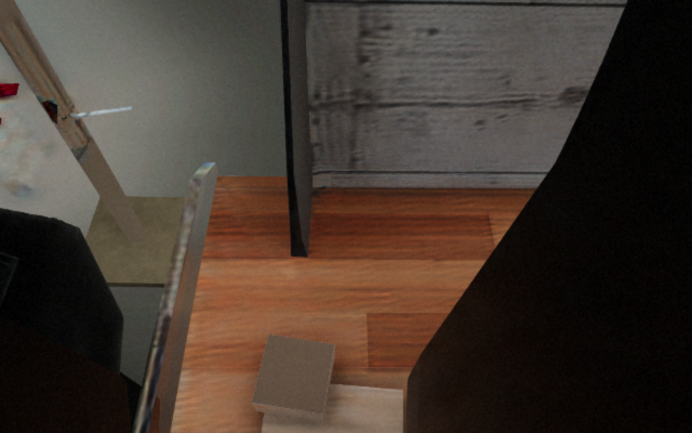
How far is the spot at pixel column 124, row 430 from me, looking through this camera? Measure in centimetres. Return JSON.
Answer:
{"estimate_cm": 9.4}
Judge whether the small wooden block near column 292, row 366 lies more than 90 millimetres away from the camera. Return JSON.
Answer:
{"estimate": true}
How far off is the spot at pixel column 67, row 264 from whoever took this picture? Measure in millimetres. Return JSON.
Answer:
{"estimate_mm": 440}
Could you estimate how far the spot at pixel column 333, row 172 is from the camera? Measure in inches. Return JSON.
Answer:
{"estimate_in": 11.0}
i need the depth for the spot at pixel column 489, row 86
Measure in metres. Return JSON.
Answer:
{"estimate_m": 0.228}
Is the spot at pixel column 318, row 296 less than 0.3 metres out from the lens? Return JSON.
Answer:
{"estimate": true}
